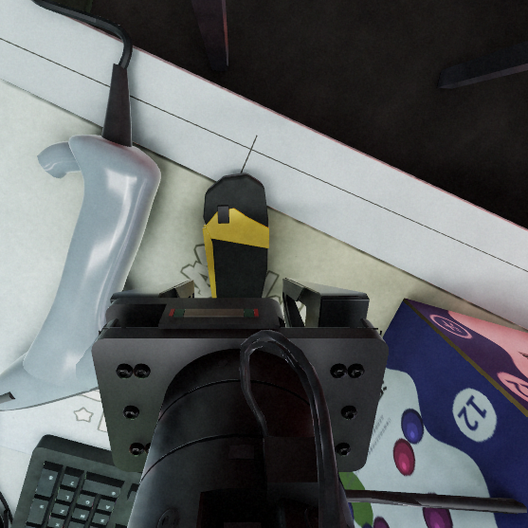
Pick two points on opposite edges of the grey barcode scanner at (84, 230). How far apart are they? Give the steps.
Actual size ≈ 22.1 cm
Opposite edges: (47, 403), (120, 66)
Size in pixels = √((120 - 47)² + (403 - 66)²) = 345 px
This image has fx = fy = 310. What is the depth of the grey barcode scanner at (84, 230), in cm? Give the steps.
Distance from the camera = focal length · actual size / size in pixels = 310 · 22.1 / 345 = 19.9 cm
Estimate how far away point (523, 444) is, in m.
0.138
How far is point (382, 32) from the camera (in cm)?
81.1
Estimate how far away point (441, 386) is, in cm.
18.7
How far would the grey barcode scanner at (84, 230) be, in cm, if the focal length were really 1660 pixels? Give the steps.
Distance from the camera = focal length · actual size / size in pixels = 1660 · 22.1 / 345 = 106.3 cm
